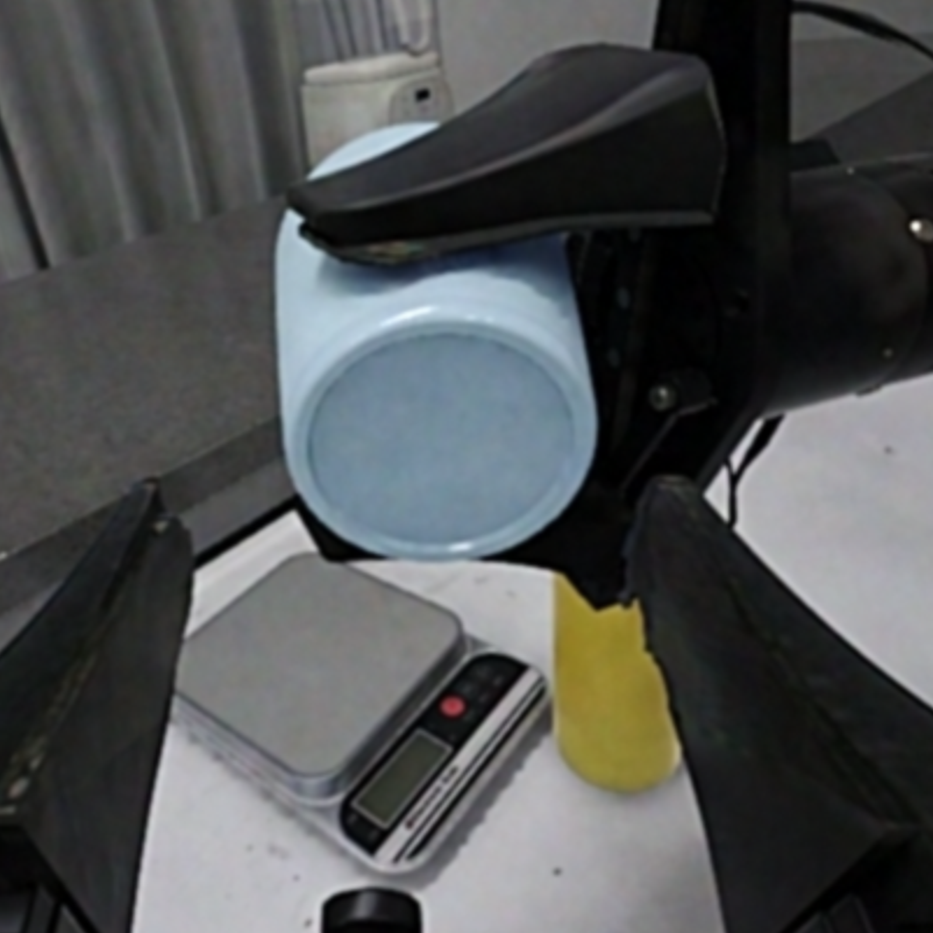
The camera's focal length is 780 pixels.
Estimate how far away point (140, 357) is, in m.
0.742
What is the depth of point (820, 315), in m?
0.160
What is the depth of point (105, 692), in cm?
10.2
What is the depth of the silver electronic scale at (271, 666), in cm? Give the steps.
Physical size ~ 14.2 cm
Edge pixels: (272, 793), (422, 598)
Size in pixels = sqrt((422 - 272)**2 + (793 - 598)**2) = 246 px
Distance = focal length * physical size / size in pixels = 780 * 14.2 / 246 = 45.0 cm
